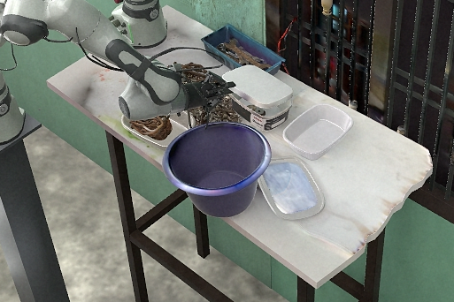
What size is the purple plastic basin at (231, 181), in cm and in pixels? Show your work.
Actual size ≈ 27.3 cm
Edge pixels: (169, 144), (257, 183)
Apparent size = √((257 − 169)² + (183 − 144)²) = 96 px
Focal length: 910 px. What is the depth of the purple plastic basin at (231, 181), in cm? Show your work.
Distance from the camera = focal length × actual size ÷ apparent size = 910 × 27.3 ÷ 96 = 258.8 cm
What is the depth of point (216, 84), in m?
2.697
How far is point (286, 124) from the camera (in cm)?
278.7
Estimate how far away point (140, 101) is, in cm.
252.8
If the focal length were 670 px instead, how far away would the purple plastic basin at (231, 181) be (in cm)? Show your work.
Distance from the camera = focal length × actual size ÷ apparent size = 670 × 27.3 ÷ 96 = 190.5 cm
